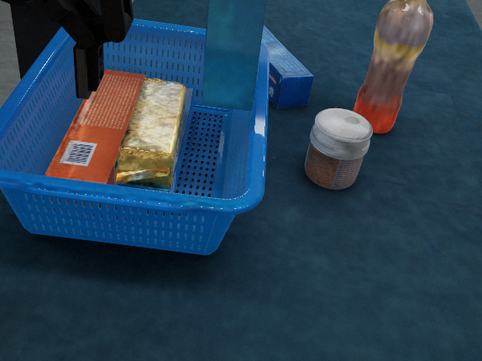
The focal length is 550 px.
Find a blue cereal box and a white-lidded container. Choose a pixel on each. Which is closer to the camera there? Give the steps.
Blue cereal box: pixel (230, 85), depth ≈ 55.2 cm
White-lidded container: pixel (344, 170), depth ≈ 65.8 cm
Depths: 55.2 < 65.8
Answer: blue cereal box
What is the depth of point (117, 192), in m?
0.47
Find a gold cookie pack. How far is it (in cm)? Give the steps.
Position in the image: (150, 112)
Edge pixels: (126, 128), (180, 138)
Span in pixels = √((180 − 126)² + (138 − 128)²) = 55 px
True span ≈ 6.0 cm
Depth = focal length × true span ÷ span in pixels = 550 × 6.0 ÷ 55 = 60.0 cm
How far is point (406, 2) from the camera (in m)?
0.68
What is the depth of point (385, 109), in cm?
76.0
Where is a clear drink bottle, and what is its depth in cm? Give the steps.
Position in the image: (391, 39)
Edge pixels: (372, 53), (413, 67)
Span in pixels = √((413 − 372)² + (67 − 53)²) = 43 px
True span ≈ 5.7 cm
Depth = focal length × true span ÷ span in pixels = 550 × 5.7 ÷ 43 = 72.9 cm
